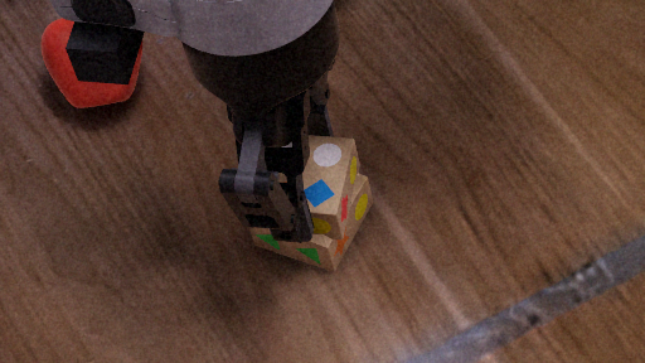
If you measured straight from the spot at pixel (423, 238) to the spot at pixel (291, 6) with a ruler, what would you get? Spell it out.
=> Two hundred thirty millimetres
camera to the spot at pixel (291, 6) distance pls
Spell it out.
=> One thousand twenty-one millimetres
What depth does the camera see the spot at pixel (423, 238) at? Spell it out.
=> One thousand two hundred thirteen millimetres
